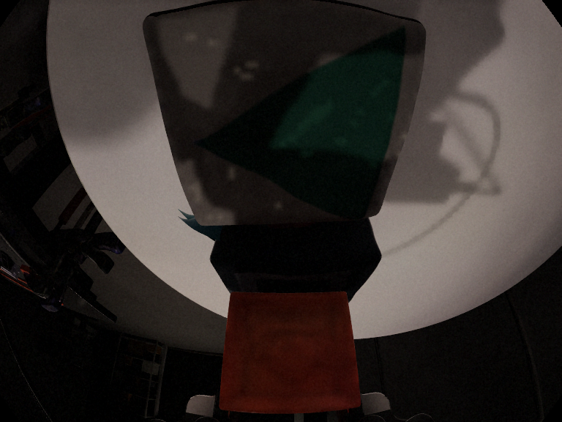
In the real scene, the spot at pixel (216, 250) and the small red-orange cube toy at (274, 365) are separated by 2.2 inches, point to point.
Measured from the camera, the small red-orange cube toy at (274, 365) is 3.0 inches away.
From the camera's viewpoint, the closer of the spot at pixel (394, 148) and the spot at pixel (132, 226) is the spot at pixel (394, 148).
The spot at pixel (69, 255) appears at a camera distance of 9.9 inches.
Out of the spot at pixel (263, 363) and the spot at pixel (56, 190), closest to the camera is the spot at pixel (263, 363).
